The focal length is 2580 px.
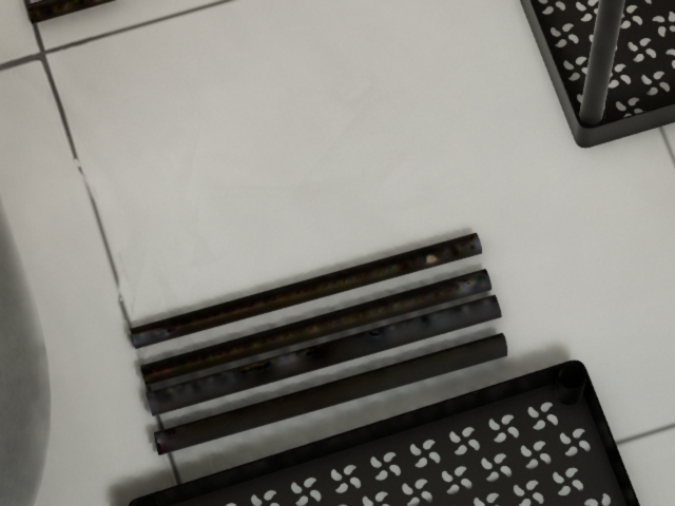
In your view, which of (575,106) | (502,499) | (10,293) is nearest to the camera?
(10,293)

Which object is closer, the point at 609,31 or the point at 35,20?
the point at 609,31

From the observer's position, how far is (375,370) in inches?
77.79

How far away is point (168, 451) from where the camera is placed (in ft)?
6.433

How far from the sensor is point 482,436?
1.971 m

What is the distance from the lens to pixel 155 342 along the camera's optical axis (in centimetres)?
199.5

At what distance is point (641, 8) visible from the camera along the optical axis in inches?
83.17

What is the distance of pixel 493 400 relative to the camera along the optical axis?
1976 mm

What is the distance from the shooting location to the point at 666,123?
2.072 meters

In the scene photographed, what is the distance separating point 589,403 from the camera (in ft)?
6.472

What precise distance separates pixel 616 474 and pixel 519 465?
0.242 feet

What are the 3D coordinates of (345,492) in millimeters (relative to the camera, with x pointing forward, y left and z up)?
(1955, -6, -182)

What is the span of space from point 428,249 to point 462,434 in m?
0.151

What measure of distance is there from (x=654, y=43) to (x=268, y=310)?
1.284ft

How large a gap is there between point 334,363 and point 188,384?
0.374 ft

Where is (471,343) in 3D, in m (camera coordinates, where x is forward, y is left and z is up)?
(1.984, -0.104, -0.069)

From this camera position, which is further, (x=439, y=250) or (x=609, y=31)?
(x=439, y=250)
